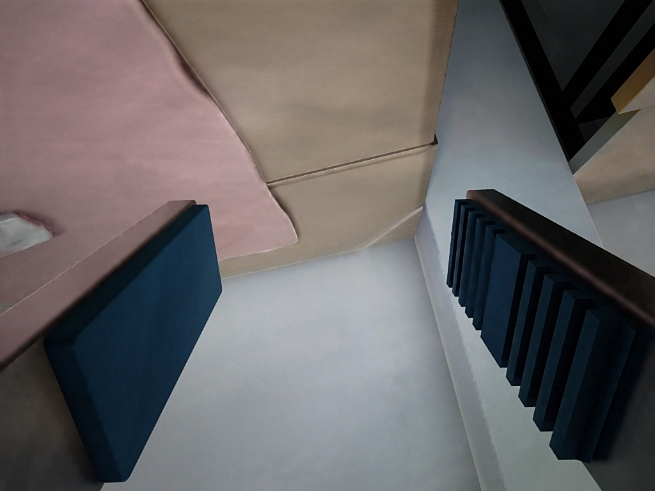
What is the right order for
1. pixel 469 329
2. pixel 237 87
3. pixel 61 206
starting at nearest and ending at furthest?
1. pixel 237 87
2. pixel 61 206
3. pixel 469 329

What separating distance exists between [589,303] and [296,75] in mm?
324

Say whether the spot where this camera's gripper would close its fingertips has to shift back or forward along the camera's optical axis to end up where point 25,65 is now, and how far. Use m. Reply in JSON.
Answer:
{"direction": "forward", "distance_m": 0.177}

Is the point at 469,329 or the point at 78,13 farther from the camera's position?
the point at 469,329

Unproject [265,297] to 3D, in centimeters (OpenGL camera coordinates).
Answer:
(-14.7, -12.3, -87.2)

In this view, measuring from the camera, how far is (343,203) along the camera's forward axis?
59.5cm

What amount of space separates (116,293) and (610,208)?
101.1 cm

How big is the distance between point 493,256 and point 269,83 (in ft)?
1.018

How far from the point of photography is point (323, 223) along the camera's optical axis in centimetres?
66.3

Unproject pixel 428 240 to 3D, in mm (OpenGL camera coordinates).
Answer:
(189, 10, -689)

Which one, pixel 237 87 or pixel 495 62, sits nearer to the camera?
pixel 237 87

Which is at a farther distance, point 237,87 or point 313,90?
point 313,90

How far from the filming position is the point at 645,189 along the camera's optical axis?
0.803 metres

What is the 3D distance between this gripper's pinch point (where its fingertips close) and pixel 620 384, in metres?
0.055

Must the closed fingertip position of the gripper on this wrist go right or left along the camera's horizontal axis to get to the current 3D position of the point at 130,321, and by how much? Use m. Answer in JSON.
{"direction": "left", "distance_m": 0.026}

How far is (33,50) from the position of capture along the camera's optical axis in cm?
25.0

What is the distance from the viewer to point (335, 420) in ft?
2.547

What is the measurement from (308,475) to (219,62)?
2.531 ft

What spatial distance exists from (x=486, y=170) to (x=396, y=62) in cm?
40.6

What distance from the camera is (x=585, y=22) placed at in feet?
3.115

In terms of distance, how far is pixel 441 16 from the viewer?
0.951 ft

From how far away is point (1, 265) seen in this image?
57.1 centimetres

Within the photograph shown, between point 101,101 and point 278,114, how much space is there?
15.1 centimetres

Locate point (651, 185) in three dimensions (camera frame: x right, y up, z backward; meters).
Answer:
(0.683, 0.128, -0.780)

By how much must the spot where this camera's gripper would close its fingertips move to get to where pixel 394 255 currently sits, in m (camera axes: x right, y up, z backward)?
(0.155, -0.023, -0.772)

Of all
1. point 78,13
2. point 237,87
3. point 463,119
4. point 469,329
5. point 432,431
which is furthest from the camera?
point 432,431

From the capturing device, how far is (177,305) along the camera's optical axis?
0.061 metres
